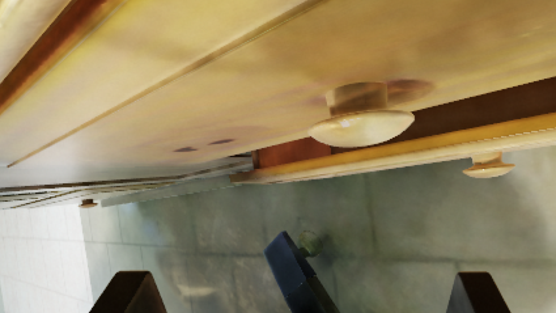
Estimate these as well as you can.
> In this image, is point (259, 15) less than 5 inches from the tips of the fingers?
yes
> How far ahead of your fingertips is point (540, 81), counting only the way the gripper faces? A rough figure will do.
12 inches
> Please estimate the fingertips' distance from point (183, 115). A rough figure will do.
4 inches
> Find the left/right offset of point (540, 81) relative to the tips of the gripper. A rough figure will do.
right: 9 inches
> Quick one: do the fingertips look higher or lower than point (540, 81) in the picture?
lower
